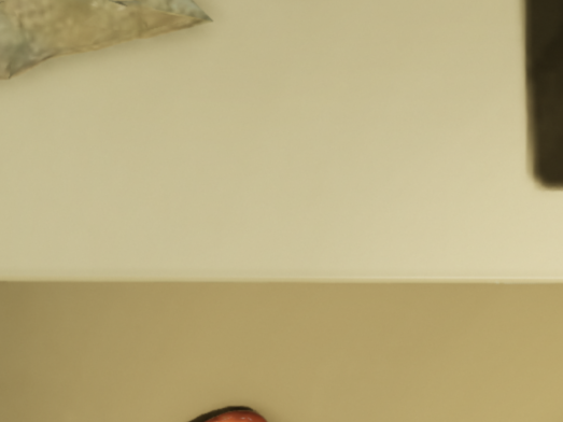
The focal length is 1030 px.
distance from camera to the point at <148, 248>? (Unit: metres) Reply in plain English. Looks like 0.43 meters.
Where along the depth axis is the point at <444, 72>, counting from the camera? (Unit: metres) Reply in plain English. The camera is 0.44 meters from the point at <444, 72>.
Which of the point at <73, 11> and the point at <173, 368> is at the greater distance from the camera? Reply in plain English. The point at <173, 368>, by depth.
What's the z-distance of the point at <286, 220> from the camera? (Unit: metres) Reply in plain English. That's 0.44 meters.
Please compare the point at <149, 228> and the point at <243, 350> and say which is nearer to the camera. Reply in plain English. That would be the point at <149, 228>.
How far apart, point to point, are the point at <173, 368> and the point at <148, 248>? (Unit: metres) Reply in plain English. I get 0.23 meters.
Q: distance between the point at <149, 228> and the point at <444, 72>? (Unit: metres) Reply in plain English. Estimated: 0.14 meters.
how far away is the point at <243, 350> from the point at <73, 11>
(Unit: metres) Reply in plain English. roughly 0.30 meters
